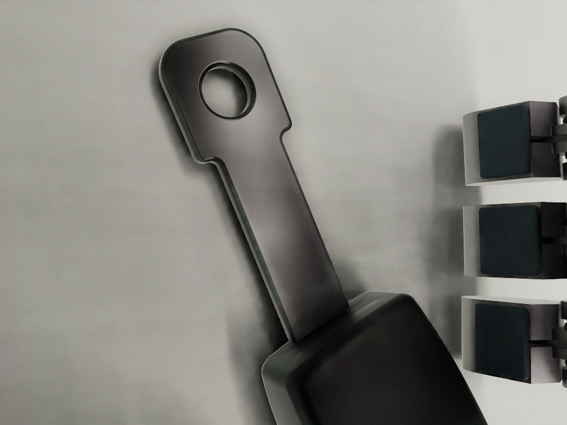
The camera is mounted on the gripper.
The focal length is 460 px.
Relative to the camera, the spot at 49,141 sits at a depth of 10.7 cm.
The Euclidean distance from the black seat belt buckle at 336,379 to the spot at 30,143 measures 8.9 cm.
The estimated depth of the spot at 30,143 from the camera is 10.5 cm.
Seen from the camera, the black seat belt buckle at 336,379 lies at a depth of 11.2 cm.
